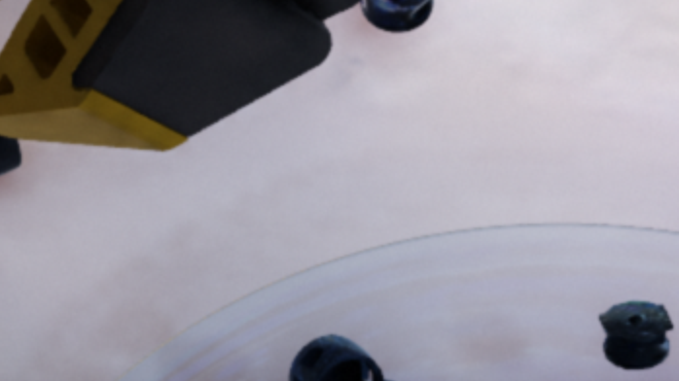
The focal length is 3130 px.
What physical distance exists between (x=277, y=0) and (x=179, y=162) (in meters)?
0.072

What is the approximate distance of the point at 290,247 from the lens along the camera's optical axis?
66.3 centimetres

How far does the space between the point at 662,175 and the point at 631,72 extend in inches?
1.12

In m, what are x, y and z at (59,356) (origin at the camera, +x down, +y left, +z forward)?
(0.034, 0.057, 0.644)

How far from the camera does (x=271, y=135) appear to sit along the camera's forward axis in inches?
26.71

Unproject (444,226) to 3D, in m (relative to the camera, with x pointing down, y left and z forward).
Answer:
(0.008, -0.022, 0.667)

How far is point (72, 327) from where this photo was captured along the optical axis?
648 mm

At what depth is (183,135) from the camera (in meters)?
0.626

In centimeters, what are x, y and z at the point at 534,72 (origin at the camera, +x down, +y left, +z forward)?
(-2.6, -4.3, 69.0)

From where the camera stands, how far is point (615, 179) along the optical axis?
2.211 feet

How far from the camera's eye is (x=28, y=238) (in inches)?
26.02

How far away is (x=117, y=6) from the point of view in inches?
23.32

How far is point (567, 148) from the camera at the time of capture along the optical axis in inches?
26.66

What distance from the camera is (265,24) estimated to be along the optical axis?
2.001ft
